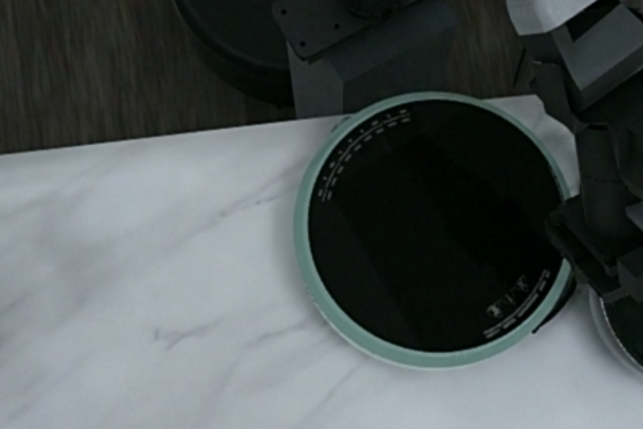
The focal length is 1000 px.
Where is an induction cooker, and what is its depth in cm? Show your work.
Location: (426, 294)
Edges: (432, 92), (432, 369)
Size in the image = 369 − 92 = 277 px
True size ≈ 26.5 cm
Depth = focal length × true size ÷ size in the image = 1000 × 26.5 ÷ 277 = 95.7 cm
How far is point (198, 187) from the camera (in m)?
1.01
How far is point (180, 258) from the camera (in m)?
0.99
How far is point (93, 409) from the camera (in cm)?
96.2
